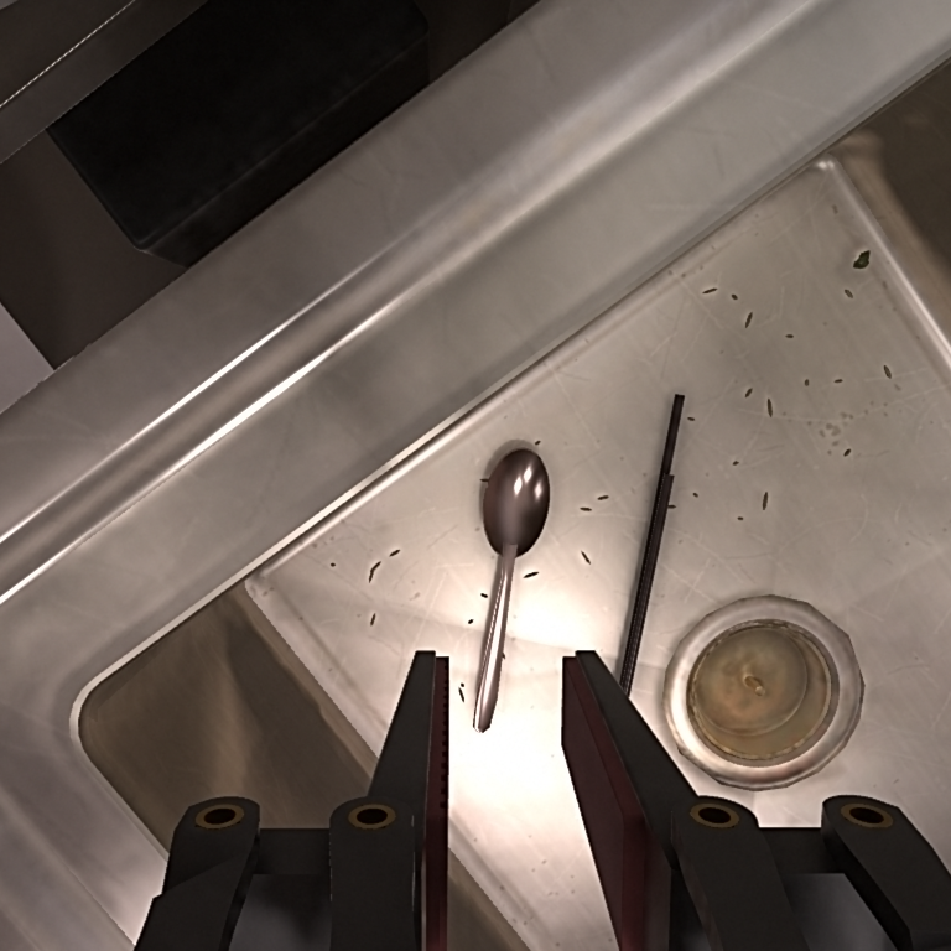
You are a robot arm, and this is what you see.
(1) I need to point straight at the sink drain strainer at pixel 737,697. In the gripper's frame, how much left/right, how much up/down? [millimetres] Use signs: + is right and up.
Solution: (156, -119)
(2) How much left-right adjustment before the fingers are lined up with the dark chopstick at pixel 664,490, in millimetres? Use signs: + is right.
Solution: 99
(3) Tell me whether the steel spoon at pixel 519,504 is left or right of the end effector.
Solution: right
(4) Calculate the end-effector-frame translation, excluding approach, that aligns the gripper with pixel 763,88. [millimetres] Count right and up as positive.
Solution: (78, 154)
